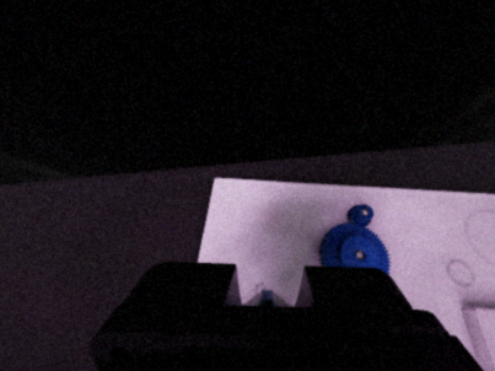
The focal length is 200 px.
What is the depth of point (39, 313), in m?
0.17
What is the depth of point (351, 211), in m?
0.20
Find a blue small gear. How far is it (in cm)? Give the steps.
Position in the image: (355, 216)
Edge pixels: (348, 210), (371, 218)
Size in pixels = √((371 − 348)² + (218 − 210)²) = 24 px
Physical size ≈ 2.3 cm
Depth = focal length × physical size / size in pixels = 200 × 2.3 / 24 = 19.2 cm
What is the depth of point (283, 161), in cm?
24.7
